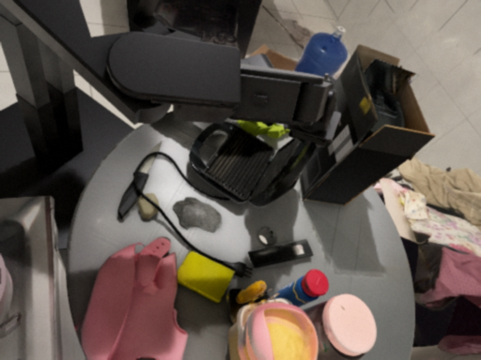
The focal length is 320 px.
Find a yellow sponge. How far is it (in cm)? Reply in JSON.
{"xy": [191, 274], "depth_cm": 70.6}
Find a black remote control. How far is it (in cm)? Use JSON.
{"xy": [257, 255], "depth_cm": 79.3}
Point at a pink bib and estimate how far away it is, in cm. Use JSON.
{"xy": [146, 292], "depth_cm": 65.2}
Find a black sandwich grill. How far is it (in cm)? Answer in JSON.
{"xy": [252, 165], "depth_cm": 89.2}
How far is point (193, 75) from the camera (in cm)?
40.8
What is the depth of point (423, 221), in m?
1.227
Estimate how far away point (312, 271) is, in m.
0.652
